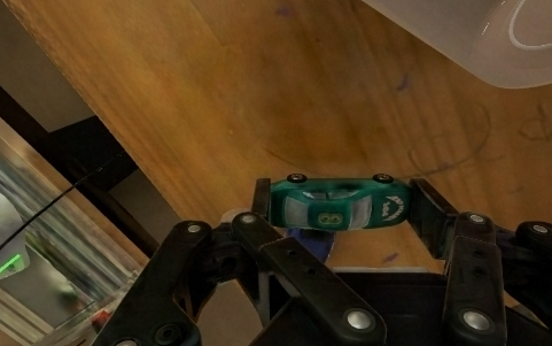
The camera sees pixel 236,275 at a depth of 0.12 meters.
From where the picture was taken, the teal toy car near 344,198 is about 0.14 meters away.
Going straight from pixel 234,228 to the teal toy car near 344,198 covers 0.05 meters.
